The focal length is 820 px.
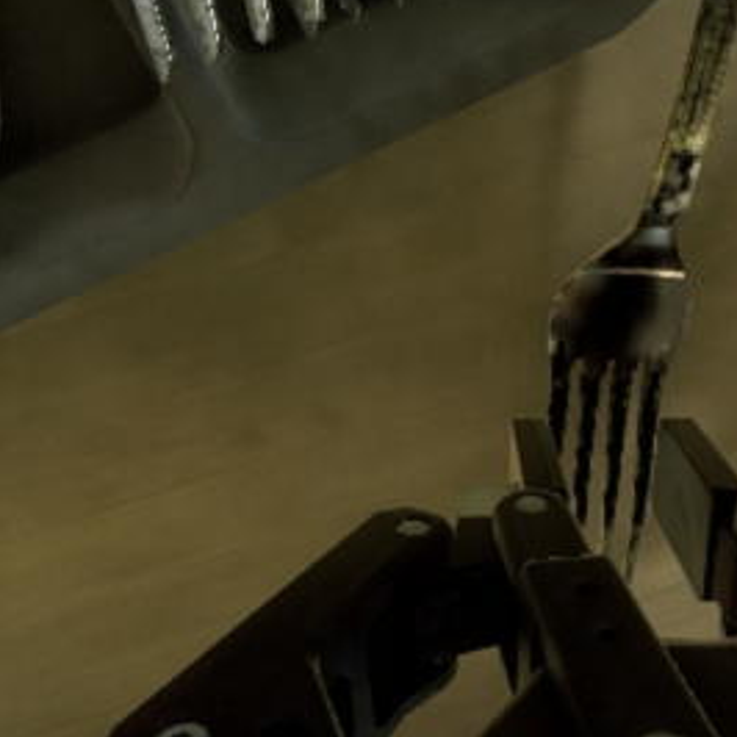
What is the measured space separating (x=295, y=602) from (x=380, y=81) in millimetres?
71

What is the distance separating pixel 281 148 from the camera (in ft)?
0.379

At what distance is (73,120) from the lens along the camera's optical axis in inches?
6.01

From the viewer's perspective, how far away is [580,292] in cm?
15.2

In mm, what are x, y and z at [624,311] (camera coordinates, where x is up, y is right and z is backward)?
(11, 49, -155)

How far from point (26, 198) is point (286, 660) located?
0.295ft

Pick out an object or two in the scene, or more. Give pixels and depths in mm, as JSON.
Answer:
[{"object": "fork", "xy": [641, 292], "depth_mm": 152}]

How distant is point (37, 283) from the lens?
0.396 ft

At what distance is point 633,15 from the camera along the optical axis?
0.112m

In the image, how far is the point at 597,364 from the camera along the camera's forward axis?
0.159 meters

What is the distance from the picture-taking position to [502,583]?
116 millimetres

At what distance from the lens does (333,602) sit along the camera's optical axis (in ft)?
0.327

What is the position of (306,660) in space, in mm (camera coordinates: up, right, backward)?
(-33, -7, -89)

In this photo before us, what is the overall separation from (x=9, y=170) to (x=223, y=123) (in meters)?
0.058
